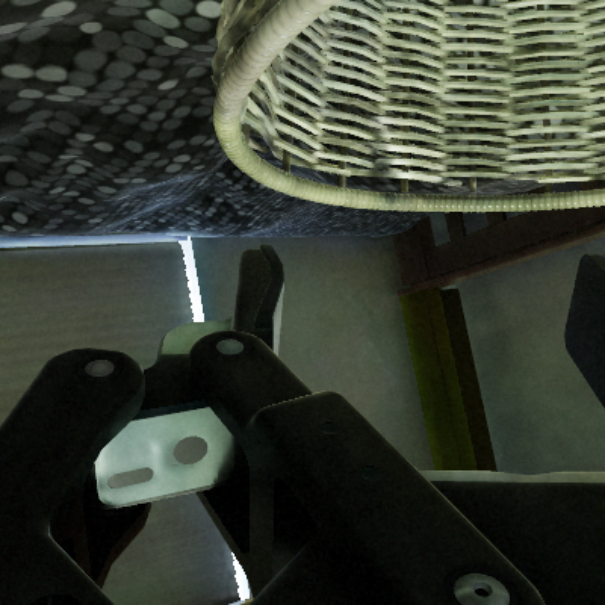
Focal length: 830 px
Query: Are the jaws nearer the wicker basket near (233, 79) or the surface at (383, 12)? Reply in plain English.
Result: I'd say the wicker basket near (233, 79).
